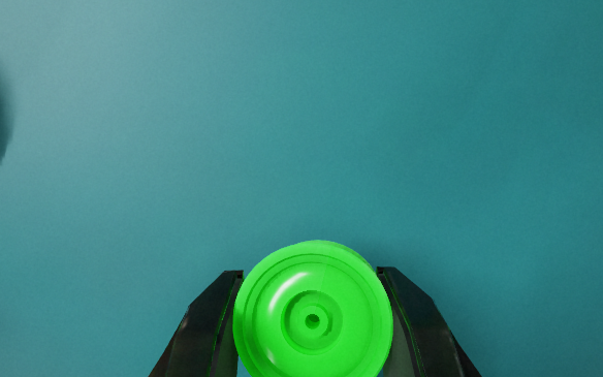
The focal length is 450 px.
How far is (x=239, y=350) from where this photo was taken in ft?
0.31

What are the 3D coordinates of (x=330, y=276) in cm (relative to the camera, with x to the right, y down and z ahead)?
(0.6, 1.9, 9.7)

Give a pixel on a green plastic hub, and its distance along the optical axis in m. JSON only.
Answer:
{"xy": [303, 353], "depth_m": 0.096}

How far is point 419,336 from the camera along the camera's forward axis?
81 millimetres

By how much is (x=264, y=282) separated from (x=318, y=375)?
23 millimetres

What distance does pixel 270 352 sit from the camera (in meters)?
0.10

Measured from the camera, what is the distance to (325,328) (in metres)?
0.10

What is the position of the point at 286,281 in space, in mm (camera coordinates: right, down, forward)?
(-3, 20, 98)

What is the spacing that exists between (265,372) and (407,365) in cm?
3.1

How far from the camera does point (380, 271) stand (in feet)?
0.36

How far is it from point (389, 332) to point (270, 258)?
29 mm

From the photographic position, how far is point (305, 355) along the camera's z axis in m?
0.10

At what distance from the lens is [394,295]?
9.7 cm

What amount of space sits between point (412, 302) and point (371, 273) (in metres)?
0.01

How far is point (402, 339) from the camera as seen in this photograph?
0.279ft
